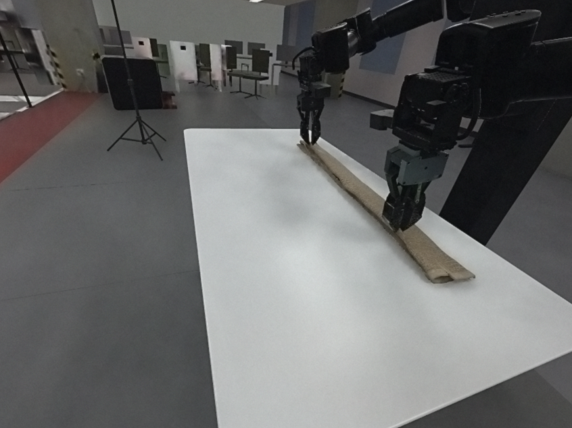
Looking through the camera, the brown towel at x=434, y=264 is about 47.8 centimeters away.
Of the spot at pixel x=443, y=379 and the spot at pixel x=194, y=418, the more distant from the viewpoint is the spot at pixel x=194, y=418.
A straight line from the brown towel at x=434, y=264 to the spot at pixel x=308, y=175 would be 46.3 centimeters long.
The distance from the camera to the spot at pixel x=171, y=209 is 202.5 centimeters.
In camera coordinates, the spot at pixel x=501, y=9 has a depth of 70.1 centimeters.
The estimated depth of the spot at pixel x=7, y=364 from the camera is 98.6 centimeters.
